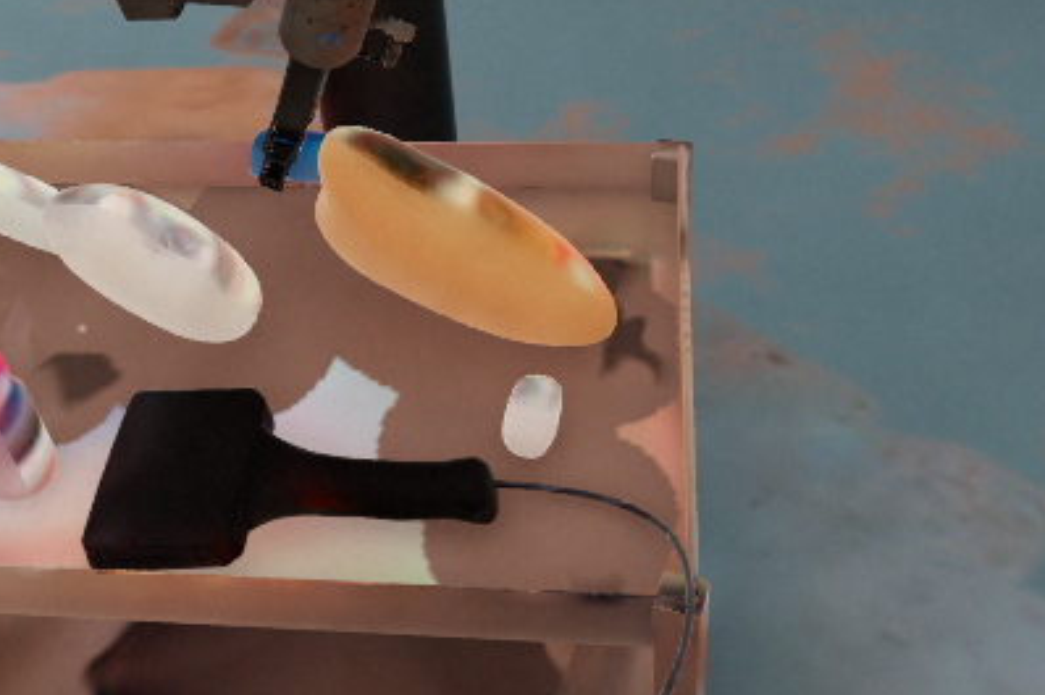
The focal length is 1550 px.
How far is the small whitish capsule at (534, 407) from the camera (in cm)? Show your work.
Actual size ≈ 5.1 cm
Edges: (522, 456), (542, 375)
Apparent size = sqrt((542 - 522)^2 + (456 - 375)^2) = 83 px
Depth = focal length * actual size / apparent size = 1550 * 5.1 / 83 = 95.2 cm
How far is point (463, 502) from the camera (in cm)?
91.8
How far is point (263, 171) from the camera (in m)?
1.10
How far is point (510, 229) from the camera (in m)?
0.96
